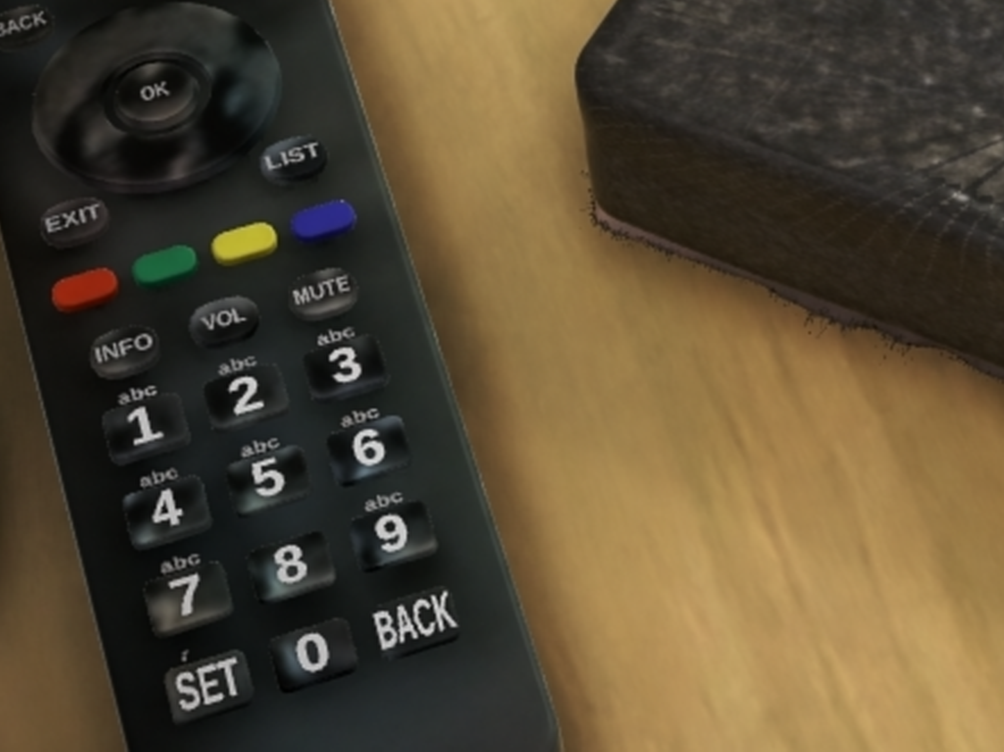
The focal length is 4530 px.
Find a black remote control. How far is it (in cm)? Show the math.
Position in the image: (346, 507)
Edges: (39, 389), (419, 285)
Apparent size = √((419 - 39)² + (389 - 285)²) = 394 px
Physical size ≈ 4.9 cm
Distance = focal length × physical size / apparent size = 4530 × 4.9 / 394 = 56.3 cm
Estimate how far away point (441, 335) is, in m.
0.596
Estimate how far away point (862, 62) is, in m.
0.582
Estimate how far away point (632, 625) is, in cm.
56.7
